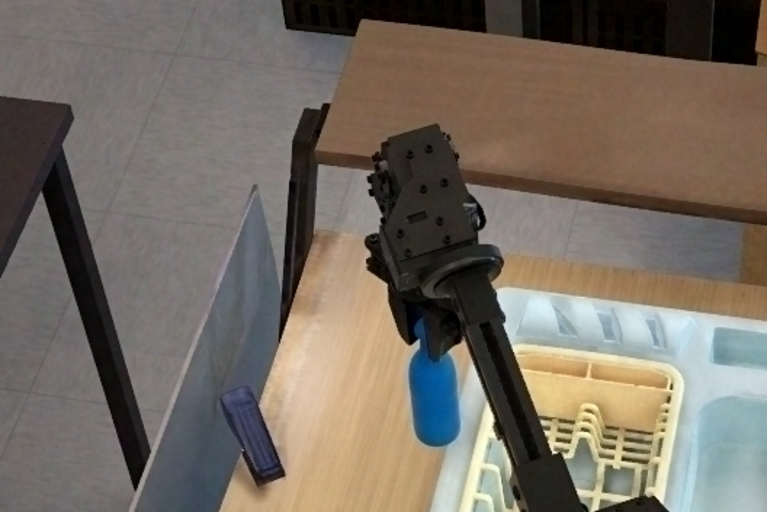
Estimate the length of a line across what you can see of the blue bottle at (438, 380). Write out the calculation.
Physical span ≈ 3.2 cm
Edge pixels: (408, 383), (457, 379)
Span in pixels = √((457 − 408)² + (383 − 379)²) = 49 px
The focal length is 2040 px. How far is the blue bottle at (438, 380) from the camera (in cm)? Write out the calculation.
Distance = focal length × physical span ÷ span in pixels = 2040 × 3.2 ÷ 49 = 133.2 cm
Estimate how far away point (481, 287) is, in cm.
114.1
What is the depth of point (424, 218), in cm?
114.9
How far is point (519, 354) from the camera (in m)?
1.445
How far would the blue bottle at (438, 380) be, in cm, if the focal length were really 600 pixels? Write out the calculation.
Distance = focal length × physical span ÷ span in pixels = 600 × 3.2 ÷ 49 = 39.2 cm
